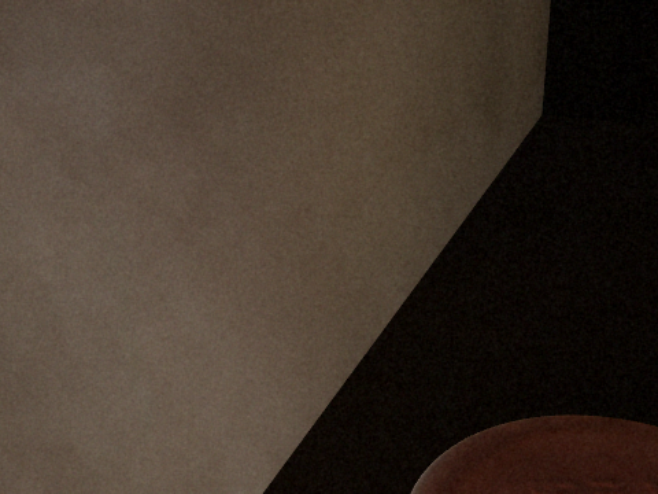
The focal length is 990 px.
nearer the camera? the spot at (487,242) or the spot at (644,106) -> Of the spot at (487,242) and the spot at (644,106), the shallower in depth is the spot at (487,242).
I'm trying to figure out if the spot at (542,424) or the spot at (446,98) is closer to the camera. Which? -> Comparing how far the spot at (542,424) and the spot at (446,98) are from the camera, the nearer is the spot at (542,424).
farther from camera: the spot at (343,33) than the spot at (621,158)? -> no
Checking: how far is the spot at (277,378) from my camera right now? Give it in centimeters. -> The picture puts the spot at (277,378) at a depth of 32 cm.
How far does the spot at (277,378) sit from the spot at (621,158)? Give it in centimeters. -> The estimated distance from the spot at (277,378) to the spot at (621,158) is 35 cm.
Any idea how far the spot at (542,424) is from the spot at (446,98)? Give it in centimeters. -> distance from the spot at (542,424) to the spot at (446,98) is roughly 33 cm
